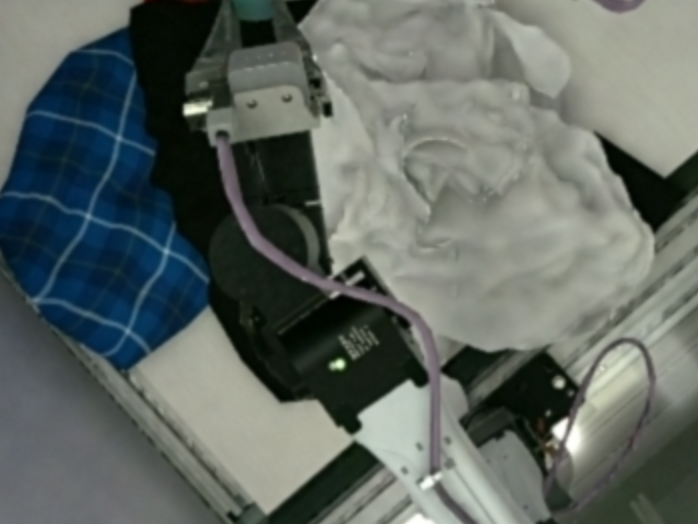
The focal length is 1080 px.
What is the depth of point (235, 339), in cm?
115.6
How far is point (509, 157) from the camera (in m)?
1.033
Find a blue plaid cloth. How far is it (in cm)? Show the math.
Location: (103, 297)
Edge pixels: (43, 86), (135, 363)
Apparent span = √((135 − 43)² + (363 − 86)²) = 292 px
Physical span ≈ 31.1 cm
Depth = focal length × physical span / apparent span = 1080 × 31.1 / 292 = 115.0 cm
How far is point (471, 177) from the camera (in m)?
1.026
